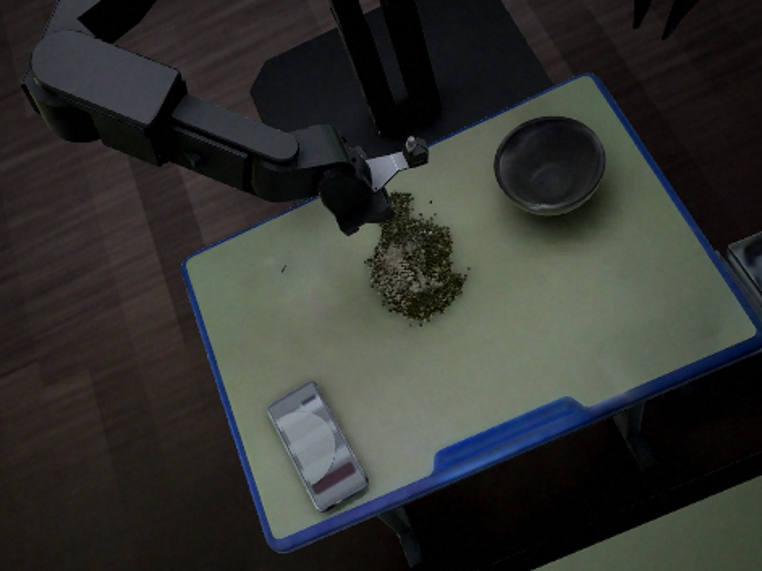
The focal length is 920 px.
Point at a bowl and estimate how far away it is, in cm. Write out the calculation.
Location: (558, 172)
Edge pixels: (493, 165), (605, 165)
Apparent span = 605 - 493 = 112 px
Real span ~ 14.2 cm
Depth = focal length * real span / apparent span = 920 * 14.2 / 112 = 116.6 cm
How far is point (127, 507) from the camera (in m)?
2.097
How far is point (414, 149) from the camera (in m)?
1.105
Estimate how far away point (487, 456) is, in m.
1.138
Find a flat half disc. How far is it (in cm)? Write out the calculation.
Location: (317, 437)
Edge pixels: (298, 410), (328, 471)
Apparent span = sqrt((328 - 298)**2 + (471 - 410)**2) = 68 px
Real span ~ 9.1 cm
Depth = focal length * real span / apparent span = 920 * 9.1 / 68 = 123.1 cm
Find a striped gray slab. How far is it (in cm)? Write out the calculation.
Location: (330, 495)
Edge pixels: (290, 391), (344, 499)
Apparent span = sqrt((344 - 290)**2 + (499 - 391)**2) = 121 px
Real span ~ 16.2 cm
Depth = focal length * real span / apparent span = 920 * 16.2 / 121 = 123.2 cm
